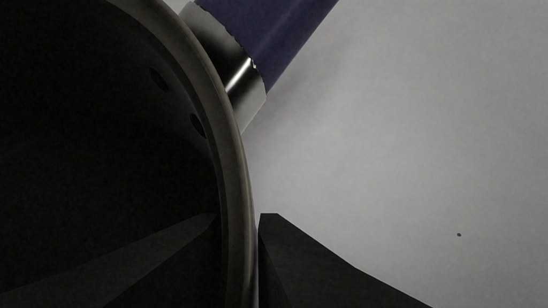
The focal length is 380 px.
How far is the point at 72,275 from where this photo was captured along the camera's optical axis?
47 millimetres

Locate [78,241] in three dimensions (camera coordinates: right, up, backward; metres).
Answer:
(-0.080, -0.036, -0.154)

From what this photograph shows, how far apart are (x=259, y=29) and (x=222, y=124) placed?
0.110 feet

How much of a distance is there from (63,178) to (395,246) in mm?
172

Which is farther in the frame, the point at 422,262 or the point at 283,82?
the point at 283,82

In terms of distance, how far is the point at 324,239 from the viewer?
21.7 cm

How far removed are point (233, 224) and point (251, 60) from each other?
47 millimetres

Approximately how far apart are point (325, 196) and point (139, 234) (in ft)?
0.37

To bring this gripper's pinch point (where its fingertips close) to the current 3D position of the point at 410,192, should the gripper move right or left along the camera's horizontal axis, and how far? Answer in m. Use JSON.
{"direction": "right", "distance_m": 0.089}

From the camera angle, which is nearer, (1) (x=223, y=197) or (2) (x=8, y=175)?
(1) (x=223, y=197)

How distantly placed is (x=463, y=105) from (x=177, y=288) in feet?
0.78

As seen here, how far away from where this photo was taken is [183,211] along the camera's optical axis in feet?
0.51

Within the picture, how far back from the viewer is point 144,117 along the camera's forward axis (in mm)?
162

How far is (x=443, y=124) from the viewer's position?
0.24 metres

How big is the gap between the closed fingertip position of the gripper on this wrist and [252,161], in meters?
0.15

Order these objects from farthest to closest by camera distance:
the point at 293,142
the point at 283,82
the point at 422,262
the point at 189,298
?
the point at 283,82 > the point at 293,142 > the point at 422,262 > the point at 189,298

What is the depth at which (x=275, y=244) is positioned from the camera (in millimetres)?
61

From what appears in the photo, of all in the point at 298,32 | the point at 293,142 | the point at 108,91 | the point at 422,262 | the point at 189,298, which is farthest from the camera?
the point at 293,142

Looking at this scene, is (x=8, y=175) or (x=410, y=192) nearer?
(x=8, y=175)

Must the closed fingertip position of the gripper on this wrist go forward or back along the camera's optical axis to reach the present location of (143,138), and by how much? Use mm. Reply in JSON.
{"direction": "forward", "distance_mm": 83}

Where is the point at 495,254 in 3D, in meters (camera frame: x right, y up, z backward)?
(0.120, -0.054, -0.204)

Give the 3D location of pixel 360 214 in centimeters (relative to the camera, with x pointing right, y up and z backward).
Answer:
(5.1, -3.6, -22.1)

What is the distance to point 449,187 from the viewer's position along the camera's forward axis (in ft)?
0.73

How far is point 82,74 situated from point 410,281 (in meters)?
0.19

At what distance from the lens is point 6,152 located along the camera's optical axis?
0.565ft

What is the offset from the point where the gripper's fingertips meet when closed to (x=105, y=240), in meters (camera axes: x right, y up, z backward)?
(-0.061, -0.016, -0.065)

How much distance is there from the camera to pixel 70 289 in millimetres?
43
